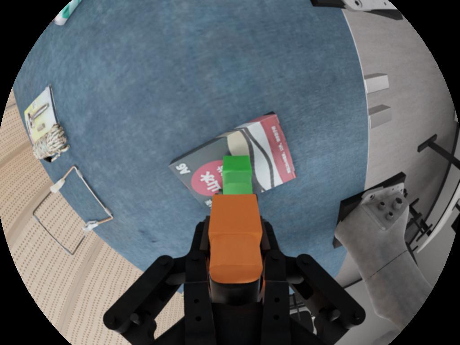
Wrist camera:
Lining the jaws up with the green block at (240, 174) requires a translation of 7 millimetres to the right and 23 millimetres up.
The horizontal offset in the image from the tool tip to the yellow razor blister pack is 345 millimetres to the left.
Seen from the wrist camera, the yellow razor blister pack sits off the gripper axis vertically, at 114 millimetres up.
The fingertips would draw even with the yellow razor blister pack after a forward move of 100 millimetres.
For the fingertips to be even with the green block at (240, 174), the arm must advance 54 millimetres.
